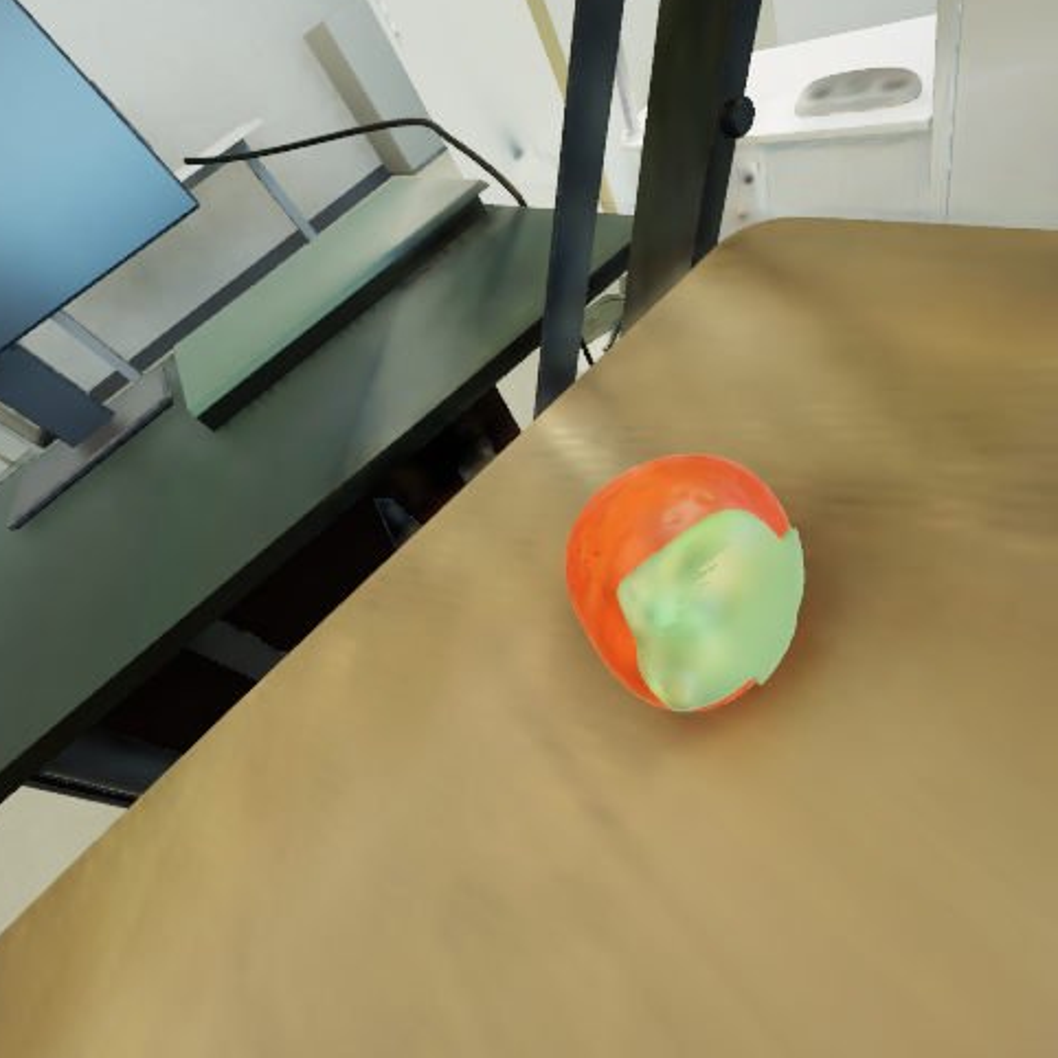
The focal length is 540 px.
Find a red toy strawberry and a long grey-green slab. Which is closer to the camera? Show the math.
Red toy strawberry: pixel (653, 582), depth: about 7.3 cm
Long grey-green slab: pixel (354, 262), depth: about 55.9 cm
Comparison: 7.3 < 55.9
Answer: red toy strawberry
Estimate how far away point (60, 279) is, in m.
0.571
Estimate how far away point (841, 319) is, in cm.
13.6
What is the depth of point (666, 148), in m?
0.180
